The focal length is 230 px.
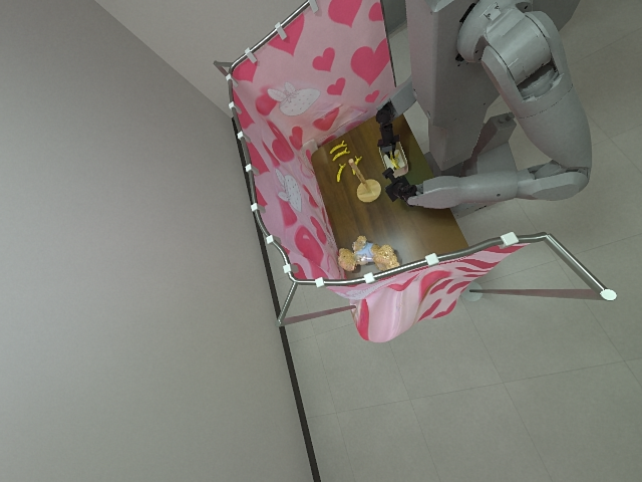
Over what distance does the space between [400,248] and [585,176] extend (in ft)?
2.159

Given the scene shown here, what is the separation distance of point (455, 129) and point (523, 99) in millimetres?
405

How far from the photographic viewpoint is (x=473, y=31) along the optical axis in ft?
1.835

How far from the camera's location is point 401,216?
120.0cm

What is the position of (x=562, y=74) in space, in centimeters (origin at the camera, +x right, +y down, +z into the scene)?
(54.5, -37.5, 52.4)

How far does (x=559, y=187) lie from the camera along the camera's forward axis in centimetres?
69.2

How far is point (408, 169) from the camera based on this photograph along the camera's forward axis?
1.231 metres

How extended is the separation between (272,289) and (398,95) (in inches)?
73.14

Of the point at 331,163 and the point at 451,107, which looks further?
the point at 331,163

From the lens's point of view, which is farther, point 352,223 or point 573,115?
point 352,223

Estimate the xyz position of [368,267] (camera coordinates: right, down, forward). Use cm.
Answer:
(25.1, 14.0, 122.3)

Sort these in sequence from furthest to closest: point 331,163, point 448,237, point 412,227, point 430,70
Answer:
point 331,163, point 412,227, point 448,237, point 430,70

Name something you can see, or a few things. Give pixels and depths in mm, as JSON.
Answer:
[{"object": "tan teddy bear", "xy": [348, 257], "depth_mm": 1174}, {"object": "wooden stand", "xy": [367, 193], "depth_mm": 1293}]

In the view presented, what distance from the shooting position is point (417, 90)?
0.878 metres

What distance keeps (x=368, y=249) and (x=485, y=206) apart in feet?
3.440

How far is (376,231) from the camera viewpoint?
4.071 ft

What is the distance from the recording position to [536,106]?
1.860 ft

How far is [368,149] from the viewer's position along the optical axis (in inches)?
53.25
